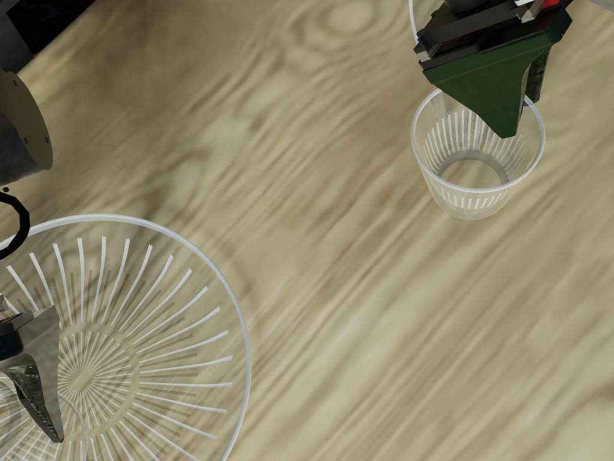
Question: What distance separates the surface at (15,147) from the camera?
Answer: 0.458 m

Question: farther from camera: the surface at (8,344) or the surface at (427,48)?
Answer: the surface at (427,48)

Question: What depth would a depth sensor at the camera report for the surface at (430,41)?
Answer: 0.549 m

Question: how far away is the surface at (50,401) from the camera in this shot
Answer: 0.527 m

